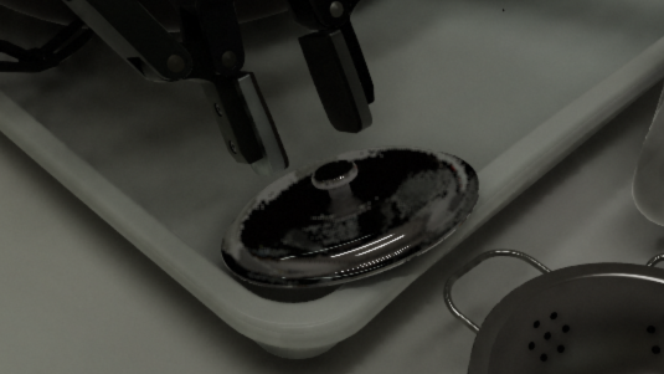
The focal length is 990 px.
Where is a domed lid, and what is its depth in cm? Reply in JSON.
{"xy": [313, 216], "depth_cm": 34.9}
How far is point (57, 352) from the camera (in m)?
0.352
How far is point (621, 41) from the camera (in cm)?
46.6
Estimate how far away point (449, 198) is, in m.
0.335
